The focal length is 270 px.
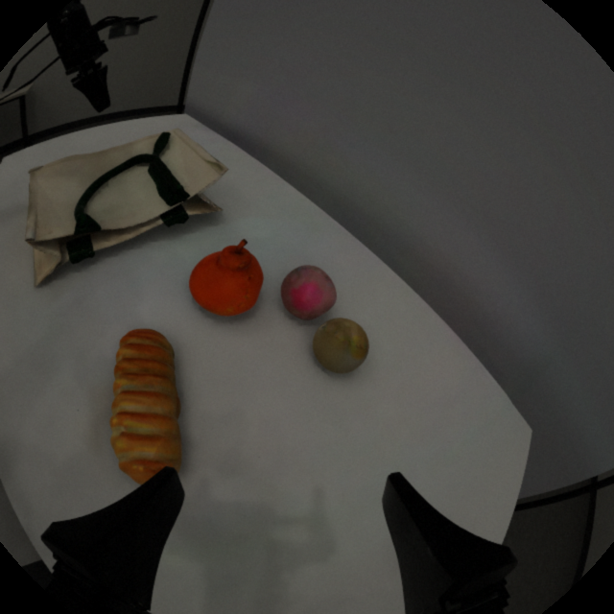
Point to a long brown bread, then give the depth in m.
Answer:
[153,437], 0.174 m

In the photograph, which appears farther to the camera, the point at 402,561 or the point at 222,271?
the point at 222,271

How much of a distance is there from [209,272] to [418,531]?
0.284m

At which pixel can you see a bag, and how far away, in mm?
(141, 183), 344 mm

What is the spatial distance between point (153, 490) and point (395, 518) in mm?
102

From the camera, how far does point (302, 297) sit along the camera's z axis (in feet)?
1.013

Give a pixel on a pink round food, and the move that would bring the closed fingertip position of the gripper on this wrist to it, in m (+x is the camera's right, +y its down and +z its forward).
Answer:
(317, 297), offset (0.025, -0.097, 0.213)

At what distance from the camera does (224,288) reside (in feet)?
0.909

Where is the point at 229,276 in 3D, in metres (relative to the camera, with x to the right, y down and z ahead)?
(-0.083, -0.033, 0.278)

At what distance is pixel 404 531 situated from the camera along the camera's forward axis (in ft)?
0.241

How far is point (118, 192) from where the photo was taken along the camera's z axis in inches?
12.76

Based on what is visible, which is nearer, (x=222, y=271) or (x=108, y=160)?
(x=222, y=271)

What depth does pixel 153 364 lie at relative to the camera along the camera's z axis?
0.210 m

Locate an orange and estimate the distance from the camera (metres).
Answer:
[239, 278], 0.284 metres

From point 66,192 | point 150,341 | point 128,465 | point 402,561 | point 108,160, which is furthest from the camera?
point 108,160

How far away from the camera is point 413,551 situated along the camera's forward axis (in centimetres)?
6.2

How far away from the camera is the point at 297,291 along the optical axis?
31.4 cm

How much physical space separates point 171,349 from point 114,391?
0.248 feet

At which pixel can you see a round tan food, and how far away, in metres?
(333, 341), 0.292 metres

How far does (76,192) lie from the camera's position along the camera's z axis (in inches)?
11.03

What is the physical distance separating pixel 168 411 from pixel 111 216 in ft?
0.931

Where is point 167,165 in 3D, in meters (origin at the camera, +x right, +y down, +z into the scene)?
(-0.234, -0.237, 0.360)
